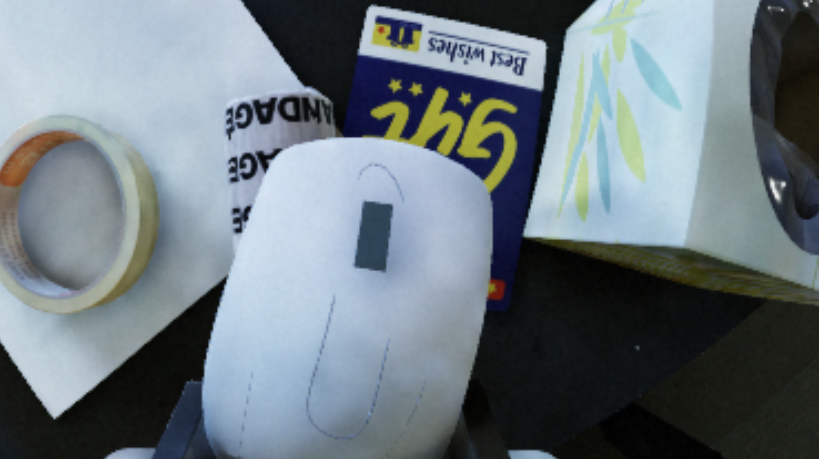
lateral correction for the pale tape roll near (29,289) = left
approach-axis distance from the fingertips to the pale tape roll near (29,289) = 0.078 m
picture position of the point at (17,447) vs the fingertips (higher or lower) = lower
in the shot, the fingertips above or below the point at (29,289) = below
